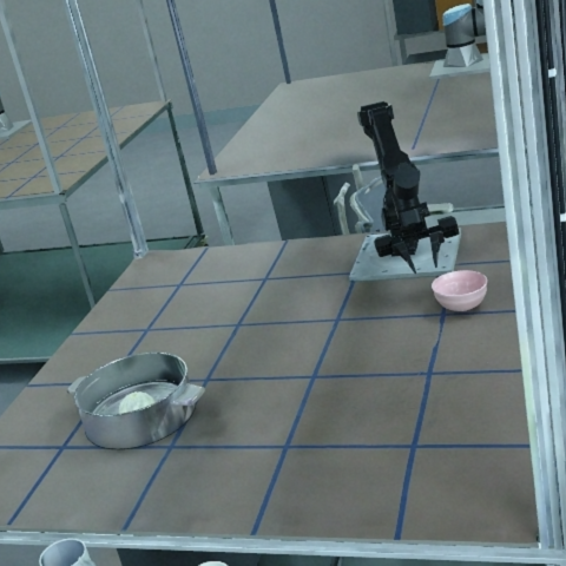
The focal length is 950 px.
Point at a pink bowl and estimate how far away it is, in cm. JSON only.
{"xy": [446, 291], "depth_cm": 212.6}
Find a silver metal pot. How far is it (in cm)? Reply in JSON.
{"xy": [168, 383], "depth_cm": 204.4}
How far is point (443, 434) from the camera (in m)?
1.690
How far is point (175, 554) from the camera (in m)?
2.275
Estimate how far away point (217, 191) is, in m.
3.350
